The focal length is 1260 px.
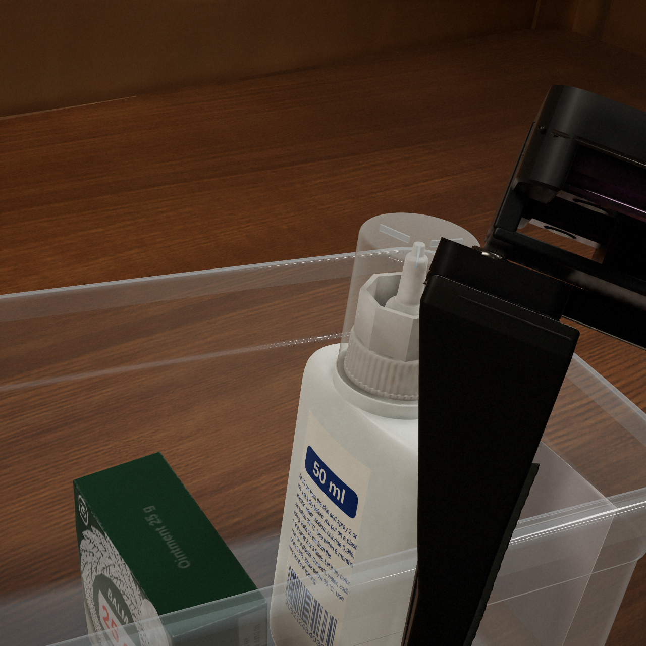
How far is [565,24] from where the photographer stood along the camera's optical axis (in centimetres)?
102.9

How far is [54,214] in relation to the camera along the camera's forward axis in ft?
1.99

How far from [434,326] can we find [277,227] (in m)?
0.47

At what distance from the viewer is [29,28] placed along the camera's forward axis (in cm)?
69.2

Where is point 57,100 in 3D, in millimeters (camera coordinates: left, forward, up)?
(152, 726, 128)

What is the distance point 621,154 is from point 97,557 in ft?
0.68

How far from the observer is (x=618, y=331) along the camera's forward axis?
0.20m

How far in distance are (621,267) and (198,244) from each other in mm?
416

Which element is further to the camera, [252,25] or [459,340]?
[252,25]

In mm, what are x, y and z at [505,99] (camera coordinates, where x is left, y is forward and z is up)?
(-123, 853, 151)

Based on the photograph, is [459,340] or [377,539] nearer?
[459,340]

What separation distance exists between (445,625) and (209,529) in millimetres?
152

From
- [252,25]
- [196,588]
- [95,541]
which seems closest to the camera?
[196,588]

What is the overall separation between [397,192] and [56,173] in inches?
7.15

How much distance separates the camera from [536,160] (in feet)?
0.53

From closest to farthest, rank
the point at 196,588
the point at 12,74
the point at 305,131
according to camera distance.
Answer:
the point at 196,588 → the point at 12,74 → the point at 305,131

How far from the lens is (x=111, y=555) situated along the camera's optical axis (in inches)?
12.41

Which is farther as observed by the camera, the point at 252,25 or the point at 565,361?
the point at 252,25

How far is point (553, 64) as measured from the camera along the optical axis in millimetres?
940

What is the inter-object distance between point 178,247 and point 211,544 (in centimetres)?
29.8

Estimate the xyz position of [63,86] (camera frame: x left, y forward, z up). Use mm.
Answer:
(149, 725, 136)

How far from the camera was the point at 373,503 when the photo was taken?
0.31 m

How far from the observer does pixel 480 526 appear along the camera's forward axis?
167mm
